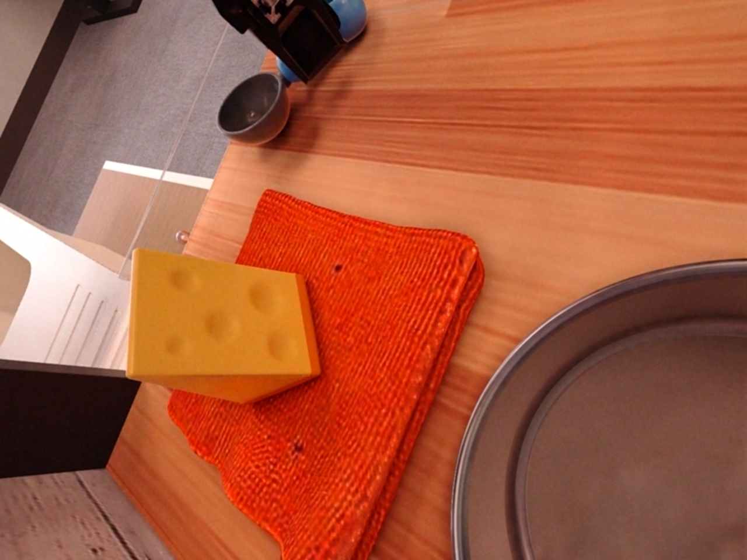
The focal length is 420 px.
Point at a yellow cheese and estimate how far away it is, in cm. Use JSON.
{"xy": [228, 350], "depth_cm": 12.2}
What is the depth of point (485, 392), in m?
0.090
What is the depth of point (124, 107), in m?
1.732
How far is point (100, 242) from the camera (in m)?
0.536
